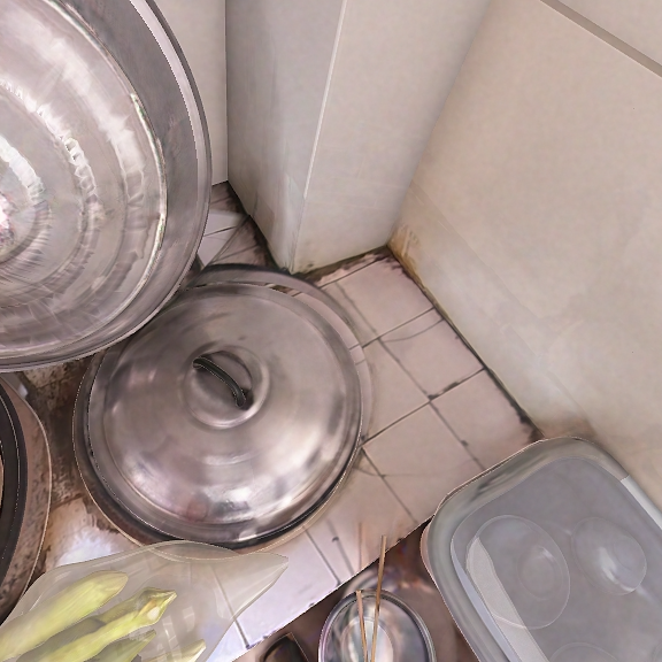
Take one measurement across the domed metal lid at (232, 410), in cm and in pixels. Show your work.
Physical size ~ 45.4 cm
Opposite edges: (121, 503), (334, 327)
Size in the image = sqrt((334 - 121)**2 + (503 - 327)**2) = 276 px
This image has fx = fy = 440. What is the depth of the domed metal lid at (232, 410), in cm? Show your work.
Distance from the camera = focal length * physical size / size in the image = 440 * 45.4 / 276 = 72.4 cm
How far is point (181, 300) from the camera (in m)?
0.841
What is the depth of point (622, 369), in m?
0.600
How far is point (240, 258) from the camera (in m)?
0.920
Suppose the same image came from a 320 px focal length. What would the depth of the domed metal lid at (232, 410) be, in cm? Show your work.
Distance from the camera = focal length * physical size / size in the image = 320 * 45.4 / 276 = 52.6 cm
